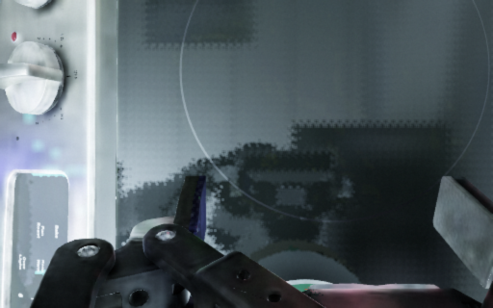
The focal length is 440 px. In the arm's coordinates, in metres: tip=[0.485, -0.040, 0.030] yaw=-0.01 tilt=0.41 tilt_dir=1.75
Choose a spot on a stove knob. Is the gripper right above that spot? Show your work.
Stove knob: at (36, 61)
Going straight down, the gripper lands at: (296, 175)
Error right in the picture ≈ -0.179 m
Error up in the picture ≈ 0.077 m
Picture right, in the arm's axes = (cos(yaw), sin(yaw)) = (cos(-0.01), sin(-0.01)) = (1.000, -0.010)
Picture up, in the arm's axes = (-sin(yaw), cos(yaw)) = (0.010, 1.000)
Move = error right × picture right + error up × picture up = -0.179 × (1.000, -0.010) + 0.077 × (0.010, 1.000) = (-0.178, 0.079) m
Goal = tip + move = (0.485, -0.040) + (-0.178, 0.079) = (0.307, 0.039) m
Length of the move = √((-0.178)² + 0.079²) = 0.195 m
Lined up (within 0.02 m)? 0.195 ≥ 0.02, so no
